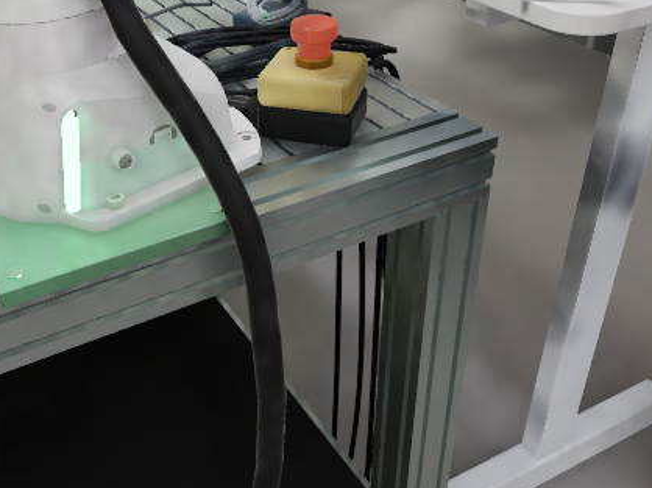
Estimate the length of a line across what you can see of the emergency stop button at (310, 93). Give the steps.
Real size: about 9.7 cm
Endpoints: (274, 139), (346, 51)
Apparent size = sqrt((346 - 274)^2 + (139 - 51)^2) = 114 px
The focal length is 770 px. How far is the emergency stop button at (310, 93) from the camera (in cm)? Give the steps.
Depth = focal length * real size / apparent size = 770 * 9.7 / 114 = 65.5 cm
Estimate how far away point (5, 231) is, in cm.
53.5
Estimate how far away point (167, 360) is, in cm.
109.8
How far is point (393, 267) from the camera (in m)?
0.73
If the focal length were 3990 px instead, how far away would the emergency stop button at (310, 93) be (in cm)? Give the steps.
Depth = focal length * real size / apparent size = 3990 * 9.7 / 114 = 339.5 cm
